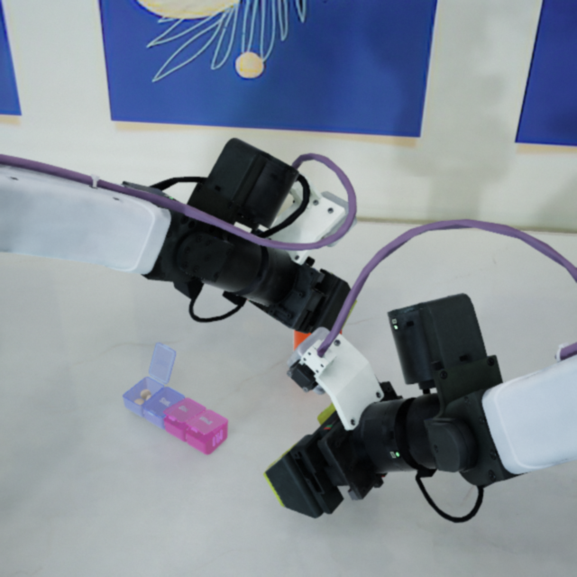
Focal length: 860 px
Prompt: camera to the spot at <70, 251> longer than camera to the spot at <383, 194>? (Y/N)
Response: N

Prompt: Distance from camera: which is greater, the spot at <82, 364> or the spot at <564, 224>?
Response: spot at <564, 224>

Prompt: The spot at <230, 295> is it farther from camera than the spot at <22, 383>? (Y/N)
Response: N

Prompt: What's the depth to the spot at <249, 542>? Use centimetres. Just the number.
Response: 77.6

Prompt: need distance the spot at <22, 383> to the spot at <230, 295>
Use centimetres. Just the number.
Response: 29.5

